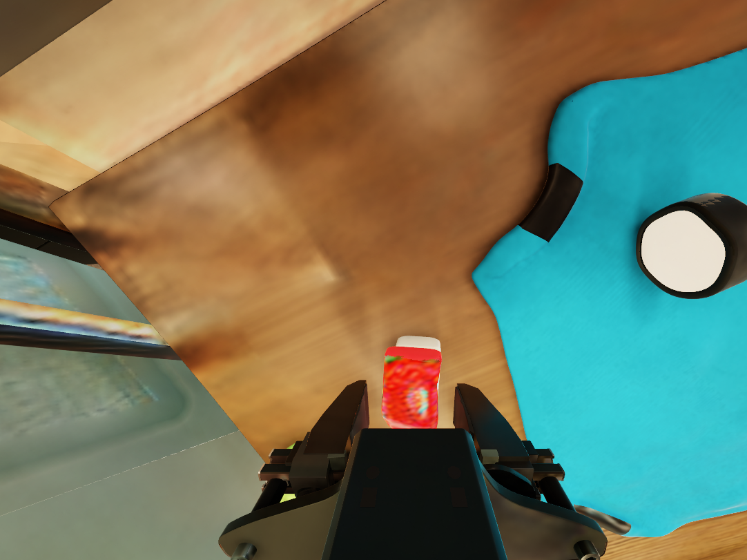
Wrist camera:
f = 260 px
Input: Left/right offset of the point at [472, 313] with respect to the end effector?
(A) left 0.034 m (B) right 0.034 m
Output: (B) right 0.034 m
Input: how far forward must the claw go to be level with the point at [360, 125]
(A) 0.052 m (B) 0.028 m
Output: (B) 0.028 m
Input: Approach-axis distance from fingertips to the point at [472, 313], please.
(A) 0.014 m (B) 0.007 m (C) 0.057 m (D) 0.028 m
Output: (D) 0.028 m
Input: Tell me the sideways distance I'd have to cover to line up with the point at [360, 125].
(A) right 0.024 m (B) left 0.024 m
Output: (B) left 0.024 m
